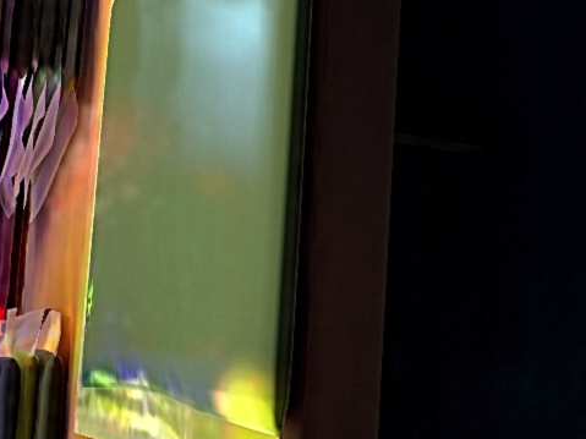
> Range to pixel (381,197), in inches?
9.5in
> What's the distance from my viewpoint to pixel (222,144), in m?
0.277m
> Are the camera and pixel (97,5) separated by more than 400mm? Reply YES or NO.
YES
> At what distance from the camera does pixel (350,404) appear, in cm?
23.2cm
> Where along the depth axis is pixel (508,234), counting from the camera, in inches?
21.9in
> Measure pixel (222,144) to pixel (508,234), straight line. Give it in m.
0.337m
